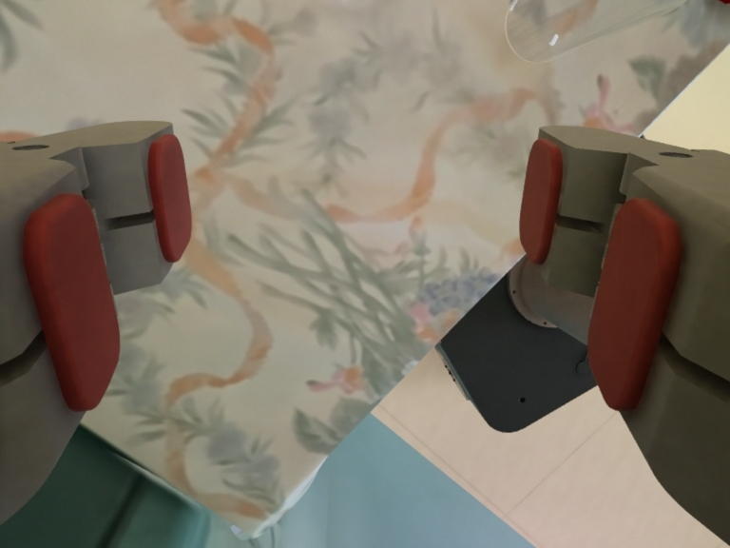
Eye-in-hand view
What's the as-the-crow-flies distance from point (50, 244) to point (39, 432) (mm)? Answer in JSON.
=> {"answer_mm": 24}
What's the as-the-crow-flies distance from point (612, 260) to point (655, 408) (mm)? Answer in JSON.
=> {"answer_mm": 24}
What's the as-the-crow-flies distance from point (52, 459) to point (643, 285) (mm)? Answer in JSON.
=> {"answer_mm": 83}
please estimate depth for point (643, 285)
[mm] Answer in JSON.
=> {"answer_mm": 65}
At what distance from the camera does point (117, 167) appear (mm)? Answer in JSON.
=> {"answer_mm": 103}
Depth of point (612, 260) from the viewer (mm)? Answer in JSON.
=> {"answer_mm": 77}
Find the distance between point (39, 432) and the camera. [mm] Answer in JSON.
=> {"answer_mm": 61}
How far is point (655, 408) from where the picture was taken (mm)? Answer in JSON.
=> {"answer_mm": 64}
